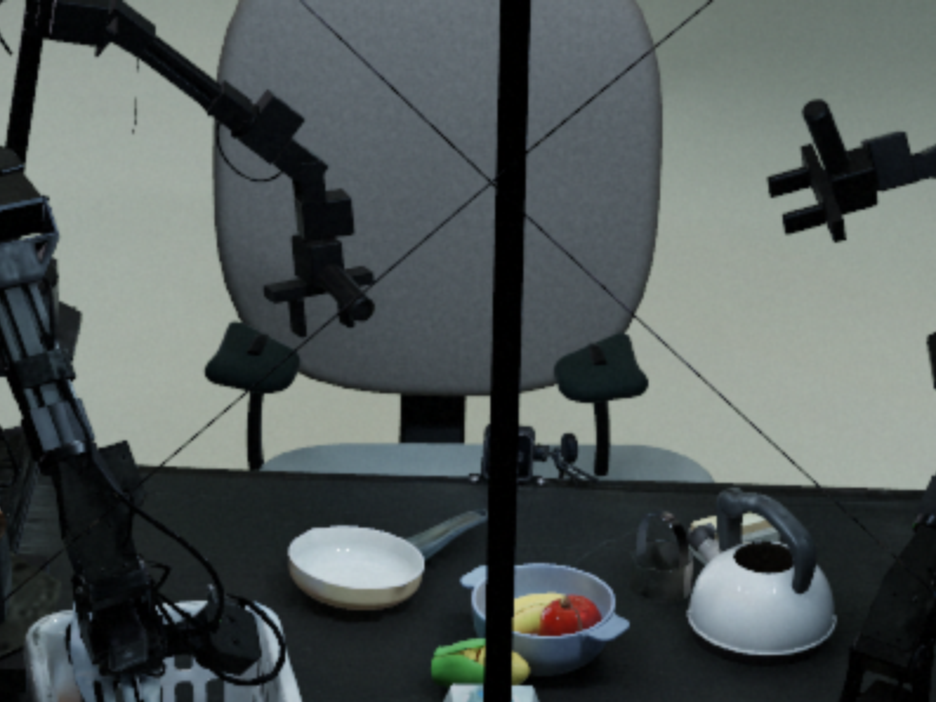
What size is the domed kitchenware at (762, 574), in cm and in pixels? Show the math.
Real size ≈ 14.2 cm
Opposite edges: (762, 495), (762, 666)
Apparent size = 666 - 495 = 171 px
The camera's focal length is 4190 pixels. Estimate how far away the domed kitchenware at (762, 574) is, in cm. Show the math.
Depth = focal length * real size / apparent size = 4190 * 14.2 / 171 = 347.9 cm
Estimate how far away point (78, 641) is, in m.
3.217
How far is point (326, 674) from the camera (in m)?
3.450
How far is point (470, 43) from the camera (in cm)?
421.7
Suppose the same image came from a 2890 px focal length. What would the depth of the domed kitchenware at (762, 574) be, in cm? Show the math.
Depth = focal length * real size / apparent size = 2890 * 14.2 / 171 = 240.0 cm
